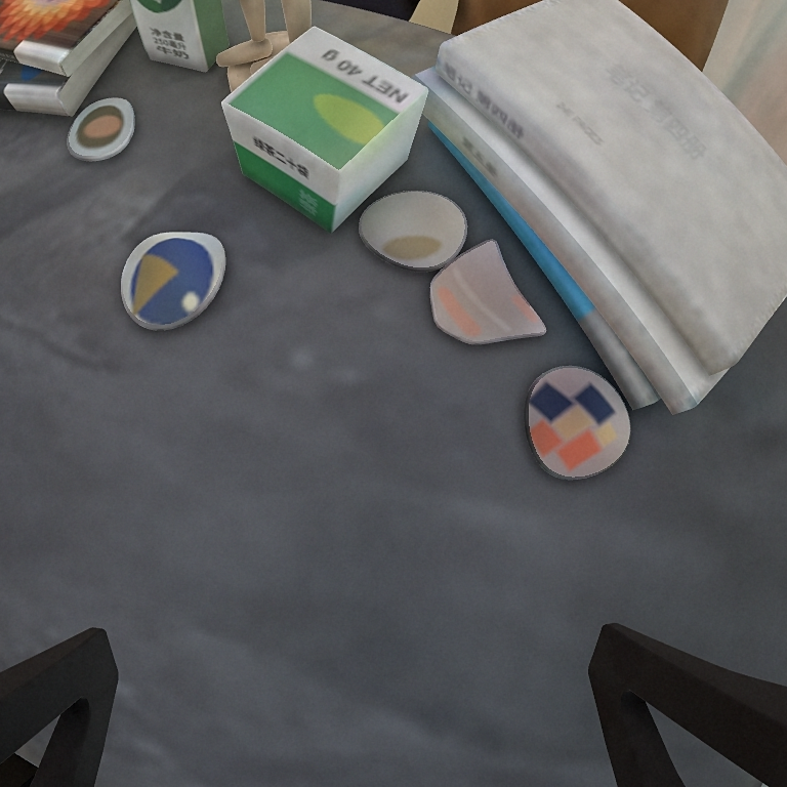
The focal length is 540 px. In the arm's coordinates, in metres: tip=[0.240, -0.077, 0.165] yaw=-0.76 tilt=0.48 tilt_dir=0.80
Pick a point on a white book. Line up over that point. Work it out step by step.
White book: at (664, 370)
Where the gripper would land: (342, 560)
Gap right in the picture: about 0.171 m
Gap up in the picture: about 0.093 m
Picture right, in the arm's axes = (cos(yaw), sin(yaw)) = (cos(-0.76), sin(-0.76)) = (0.725, -0.689)
Picture up, in the arm's axes = (-sin(yaw), cos(yaw)) = (0.689, 0.725)
Move = gap right * picture right + gap up * picture up = 0.171 * (0.725, -0.689) + 0.093 * (0.689, 0.725) = (0.188, -0.050) m
New position = tip + move = (0.240, -0.077) + (0.188, -0.050) = (0.428, -0.127) m
Distance to move = sqrt(0.188^2 + (-0.050)^2) = 0.195 m
Lined up already (within 0.02 m)? 0.195 >= 0.02, so no
